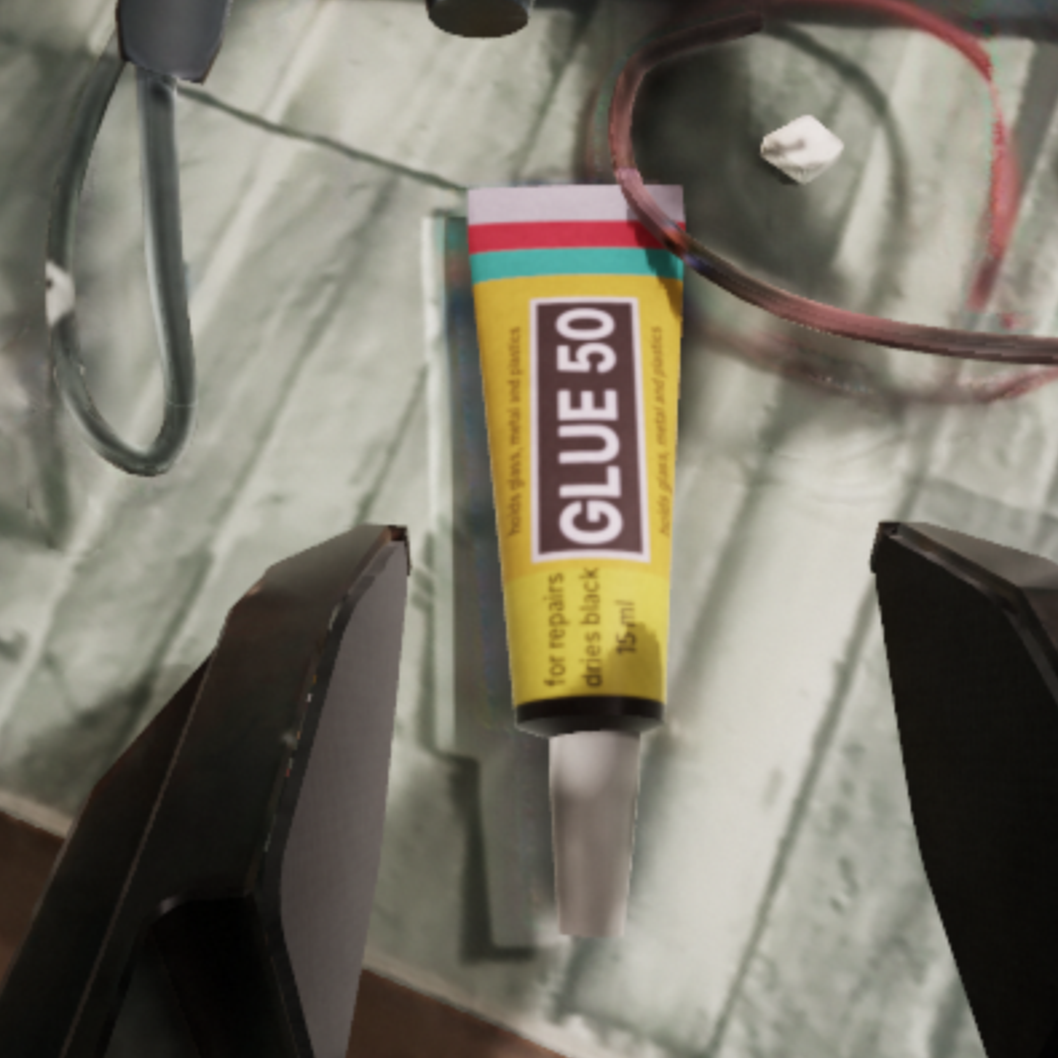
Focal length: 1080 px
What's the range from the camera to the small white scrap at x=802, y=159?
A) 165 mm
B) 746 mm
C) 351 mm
A)
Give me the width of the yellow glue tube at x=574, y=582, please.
25 mm
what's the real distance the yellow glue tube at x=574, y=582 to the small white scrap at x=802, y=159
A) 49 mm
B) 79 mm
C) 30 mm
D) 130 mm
B)
